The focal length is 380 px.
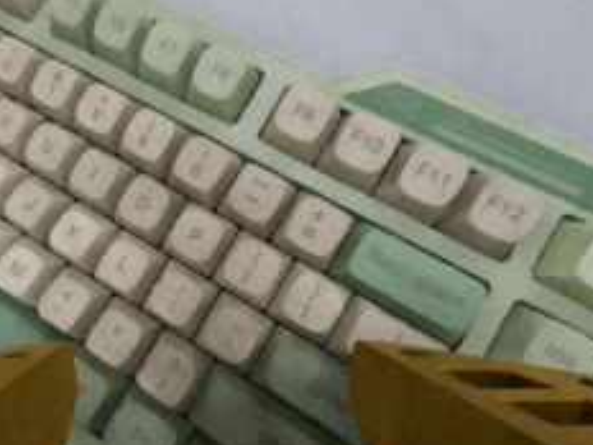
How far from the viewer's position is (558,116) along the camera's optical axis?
6.75 inches

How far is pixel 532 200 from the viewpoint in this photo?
0.378 feet

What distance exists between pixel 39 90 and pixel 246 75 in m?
0.068

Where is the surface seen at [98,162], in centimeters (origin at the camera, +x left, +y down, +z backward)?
(6.4, -1.9, -10.7)

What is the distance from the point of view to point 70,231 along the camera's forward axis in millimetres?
103

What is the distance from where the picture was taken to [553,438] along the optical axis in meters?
0.044

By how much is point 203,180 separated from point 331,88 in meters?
0.049

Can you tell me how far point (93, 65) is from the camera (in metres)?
0.118

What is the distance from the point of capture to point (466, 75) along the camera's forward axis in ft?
0.560

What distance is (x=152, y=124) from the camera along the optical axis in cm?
11.0

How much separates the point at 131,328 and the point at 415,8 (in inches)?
6.52

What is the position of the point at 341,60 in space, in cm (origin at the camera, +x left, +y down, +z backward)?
(-1.2, -6.5, -16.5)

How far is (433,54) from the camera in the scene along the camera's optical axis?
17.1cm

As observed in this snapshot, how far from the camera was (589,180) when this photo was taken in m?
0.129

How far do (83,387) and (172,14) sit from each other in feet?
0.406

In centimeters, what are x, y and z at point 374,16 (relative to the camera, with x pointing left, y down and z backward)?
(-2.5, -8.4, -17.2)
